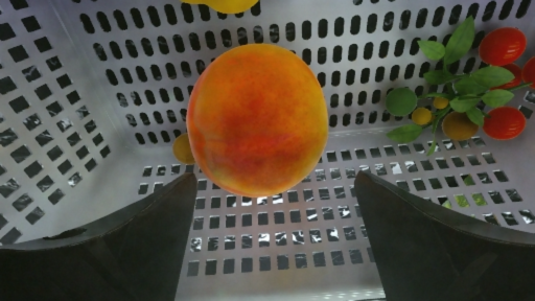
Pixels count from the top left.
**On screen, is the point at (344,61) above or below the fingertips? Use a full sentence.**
In the picture, the point at (344,61) is above the fingertips.

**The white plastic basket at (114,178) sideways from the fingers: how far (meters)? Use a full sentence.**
The left/right gap between the gripper fingers and the white plastic basket at (114,178) measures 0.112 meters left.

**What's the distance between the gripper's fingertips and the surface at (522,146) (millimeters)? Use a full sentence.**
Right now, the surface at (522,146) is 171 millimeters from the gripper tips.

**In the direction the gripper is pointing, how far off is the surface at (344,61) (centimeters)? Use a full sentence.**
Measured along the approach axis, the fingertips are short of the surface at (344,61) by 7.0 centimeters.

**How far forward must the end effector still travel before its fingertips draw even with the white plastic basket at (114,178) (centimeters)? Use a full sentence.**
The approach depth from the fingertips to the white plastic basket at (114,178) is about 2.3 centimeters.

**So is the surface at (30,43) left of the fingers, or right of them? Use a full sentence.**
Aligning the TCP with the surface at (30,43) requires a shift to the left.

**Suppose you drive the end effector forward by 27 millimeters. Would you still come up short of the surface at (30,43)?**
Yes

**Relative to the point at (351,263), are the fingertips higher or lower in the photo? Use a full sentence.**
In the photo, the fingertips appear higher than the point at (351,263).

